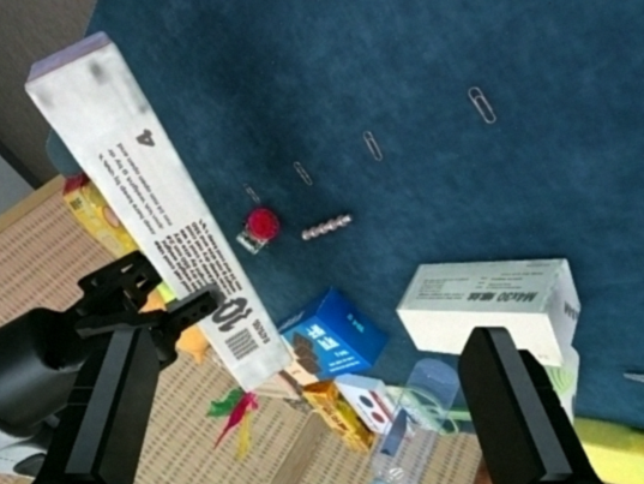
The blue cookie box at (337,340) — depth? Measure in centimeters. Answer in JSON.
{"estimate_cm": 53.6}

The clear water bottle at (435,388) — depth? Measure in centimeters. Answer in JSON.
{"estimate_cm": 51.2}

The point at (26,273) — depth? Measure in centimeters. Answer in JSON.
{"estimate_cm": 96.1}

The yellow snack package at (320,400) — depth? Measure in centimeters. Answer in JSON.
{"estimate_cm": 70.8}

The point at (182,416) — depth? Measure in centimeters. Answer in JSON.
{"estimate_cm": 103.4}

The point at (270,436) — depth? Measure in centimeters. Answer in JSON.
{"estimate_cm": 109.6}

